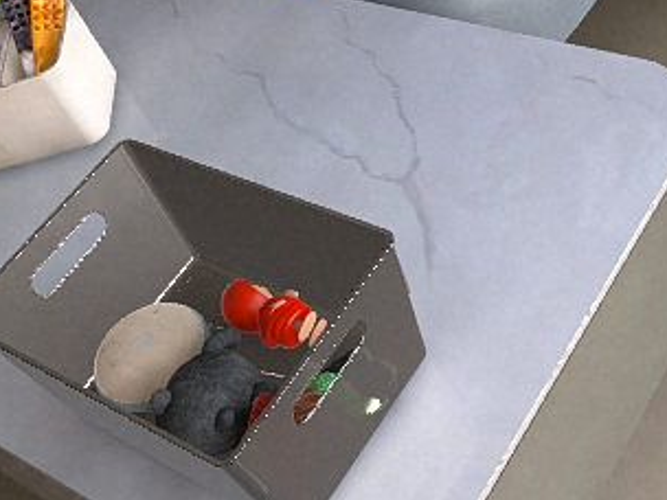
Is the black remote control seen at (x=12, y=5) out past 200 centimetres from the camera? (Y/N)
N
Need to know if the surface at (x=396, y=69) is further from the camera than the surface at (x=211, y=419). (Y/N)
Y
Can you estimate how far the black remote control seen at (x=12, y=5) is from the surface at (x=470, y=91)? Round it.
roughly 49 centimetres
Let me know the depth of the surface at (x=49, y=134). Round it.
roughly 112 centimetres
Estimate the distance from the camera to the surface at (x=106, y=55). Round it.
roughly 123 centimetres
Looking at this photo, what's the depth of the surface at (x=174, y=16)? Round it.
roughly 124 centimetres
